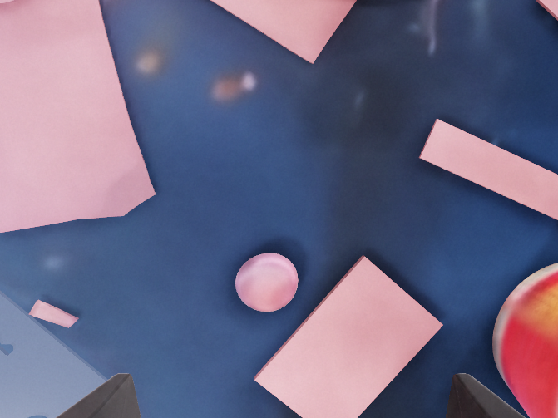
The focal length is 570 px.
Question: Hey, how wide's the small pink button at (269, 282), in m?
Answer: 0.019 m

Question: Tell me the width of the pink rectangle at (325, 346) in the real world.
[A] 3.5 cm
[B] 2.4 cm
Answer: A

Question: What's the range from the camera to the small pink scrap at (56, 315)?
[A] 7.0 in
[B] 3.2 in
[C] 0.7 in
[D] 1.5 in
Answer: A

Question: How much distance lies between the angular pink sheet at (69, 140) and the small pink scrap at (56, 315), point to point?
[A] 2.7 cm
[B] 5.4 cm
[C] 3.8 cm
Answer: B

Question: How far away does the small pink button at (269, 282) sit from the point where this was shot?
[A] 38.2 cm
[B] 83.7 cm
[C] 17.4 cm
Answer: C

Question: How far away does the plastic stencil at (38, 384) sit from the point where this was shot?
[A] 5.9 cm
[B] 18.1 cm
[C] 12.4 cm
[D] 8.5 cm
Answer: B

